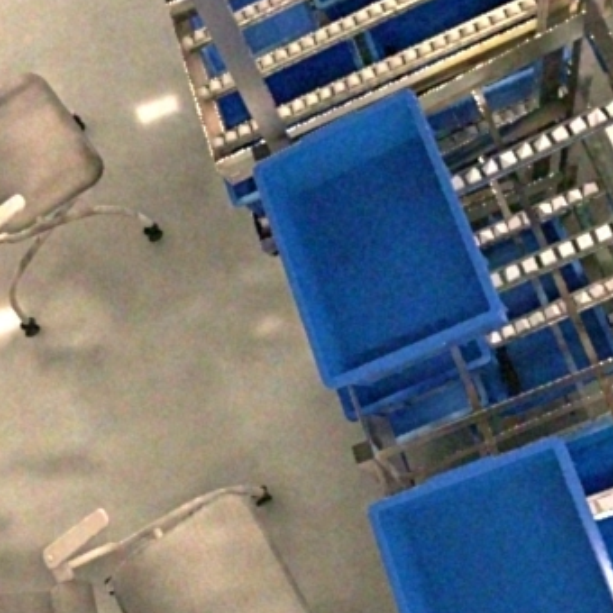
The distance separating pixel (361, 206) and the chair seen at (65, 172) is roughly 1.13 metres.
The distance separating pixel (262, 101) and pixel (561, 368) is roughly 1.13 metres.
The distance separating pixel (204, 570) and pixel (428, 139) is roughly 1.23 metres.
